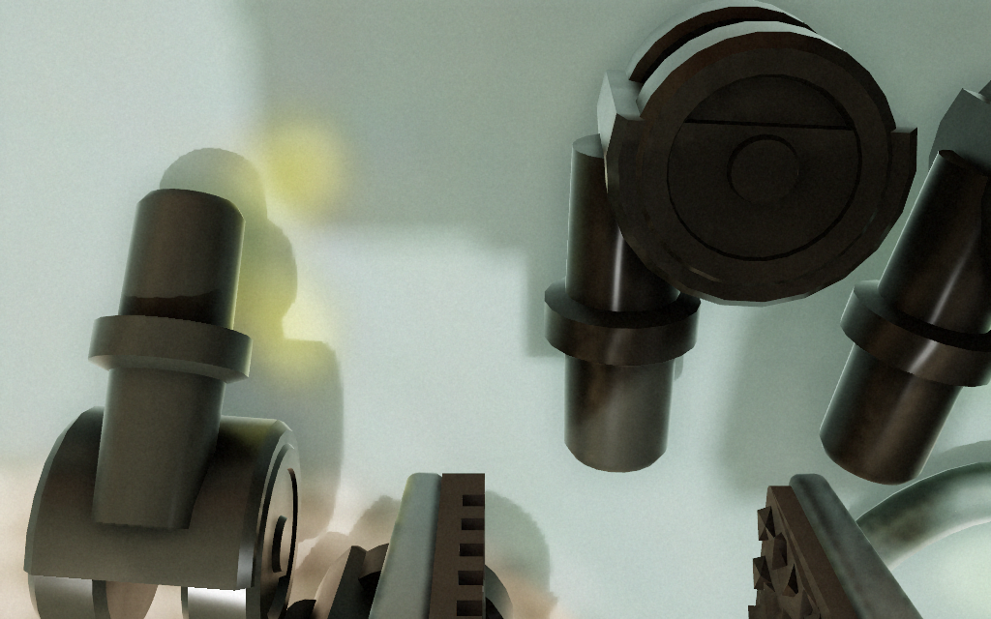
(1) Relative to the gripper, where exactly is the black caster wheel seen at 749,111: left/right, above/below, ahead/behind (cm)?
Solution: right by 1.5 centimetres, up by 4.2 centimetres, forward by 2.1 centimetres
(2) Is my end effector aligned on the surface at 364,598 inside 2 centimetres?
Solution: no
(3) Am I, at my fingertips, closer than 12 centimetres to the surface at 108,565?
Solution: yes
